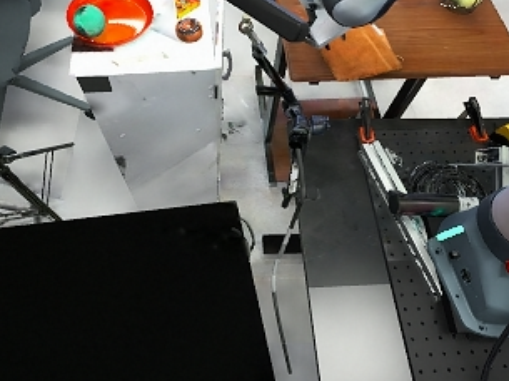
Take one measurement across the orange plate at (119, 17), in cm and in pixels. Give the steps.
Real span ≈ 18.6 cm
Opposite edges: (66, 15), (153, 15)
Span in the image = 153 - 66 = 87 px
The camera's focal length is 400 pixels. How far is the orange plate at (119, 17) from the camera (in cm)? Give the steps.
Depth = focal length * real span / span in the image = 400 * 18.6 / 87 = 85.5 cm
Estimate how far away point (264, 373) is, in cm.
68.7
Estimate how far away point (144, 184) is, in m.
1.265
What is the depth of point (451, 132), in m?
0.933
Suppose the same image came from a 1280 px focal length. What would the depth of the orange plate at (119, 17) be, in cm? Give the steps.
Depth = focal length * real span / span in the image = 1280 * 18.6 / 87 = 273.7 cm
